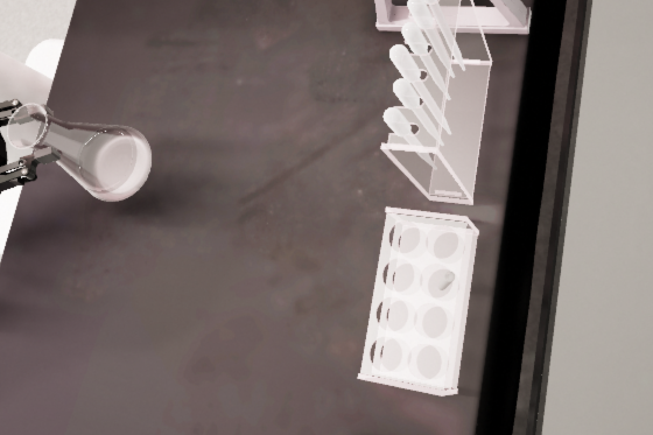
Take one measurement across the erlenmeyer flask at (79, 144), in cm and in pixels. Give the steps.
Actual size ≈ 15.2 cm
Opposite edges: (14, 112), (146, 178)
Apparent size = √((146 - 14)² + (178 - 112)²) = 148 px
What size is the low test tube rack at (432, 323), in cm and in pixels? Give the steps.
Actual size ≈ 15.6 cm
Opposite edges: (406, 388), (436, 213)
Apparent size = √((436 - 406)² + (388 - 213)²) = 178 px
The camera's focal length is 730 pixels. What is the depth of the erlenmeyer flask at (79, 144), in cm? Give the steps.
Depth = focal length · actual size / apparent size = 730 · 15.2 / 148 = 75.0 cm
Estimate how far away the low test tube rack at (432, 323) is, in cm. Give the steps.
Depth = focal length · actual size / apparent size = 730 · 15.6 / 178 = 64.0 cm
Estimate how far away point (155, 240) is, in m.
0.83
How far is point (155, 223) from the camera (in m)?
0.84
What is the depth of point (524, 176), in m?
0.83
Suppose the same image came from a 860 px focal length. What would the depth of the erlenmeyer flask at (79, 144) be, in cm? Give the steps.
Depth = focal length · actual size / apparent size = 860 · 15.2 / 148 = 88.3 cm
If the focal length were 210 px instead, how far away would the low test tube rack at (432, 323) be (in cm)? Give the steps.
Depth = focal length · actual size / apparent size = 210 · 15.6 / 178 = 18.4 cm
